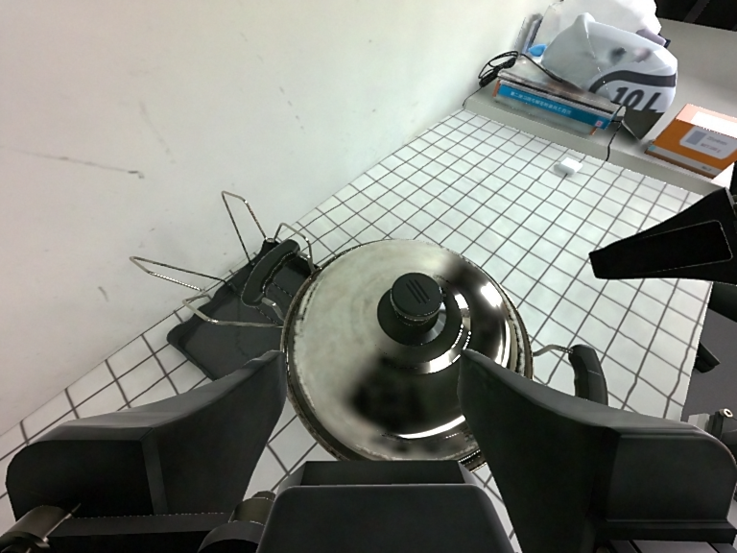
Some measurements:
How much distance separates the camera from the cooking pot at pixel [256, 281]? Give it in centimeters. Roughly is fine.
Roughly 25cm.
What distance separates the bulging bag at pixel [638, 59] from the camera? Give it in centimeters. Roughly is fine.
It's 56cm away.
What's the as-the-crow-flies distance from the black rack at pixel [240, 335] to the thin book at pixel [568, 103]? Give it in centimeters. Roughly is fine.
I'd say 86cm.
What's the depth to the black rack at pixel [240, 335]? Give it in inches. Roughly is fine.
Around 15in.
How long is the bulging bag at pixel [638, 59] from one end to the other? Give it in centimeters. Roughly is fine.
Somewhere around 28cm.
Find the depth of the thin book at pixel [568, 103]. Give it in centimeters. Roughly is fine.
Estimated at 64cm.
